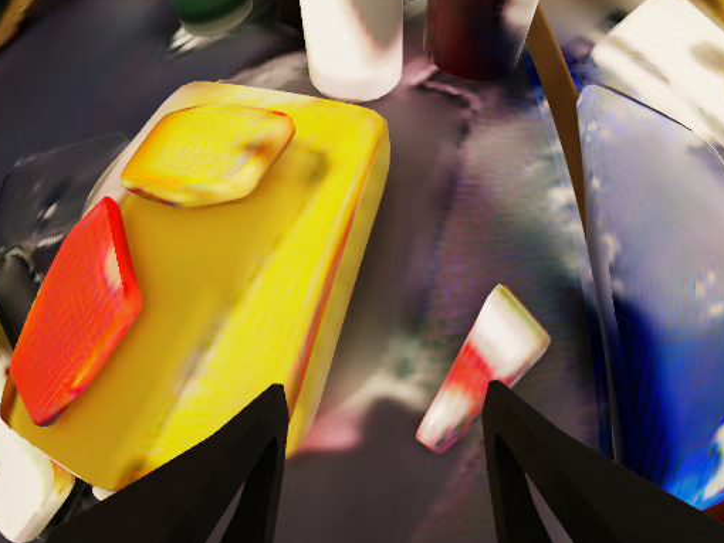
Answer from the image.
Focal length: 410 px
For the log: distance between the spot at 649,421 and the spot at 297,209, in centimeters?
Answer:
About 20.1 cm apart.
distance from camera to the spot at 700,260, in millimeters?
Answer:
Looks like 191 mm.
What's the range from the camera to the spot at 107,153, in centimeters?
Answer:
22.0 cm.
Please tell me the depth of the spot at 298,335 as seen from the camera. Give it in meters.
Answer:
0.141 m.
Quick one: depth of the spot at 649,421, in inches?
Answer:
6.6 in from the camera.
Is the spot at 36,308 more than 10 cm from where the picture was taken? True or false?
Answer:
True.
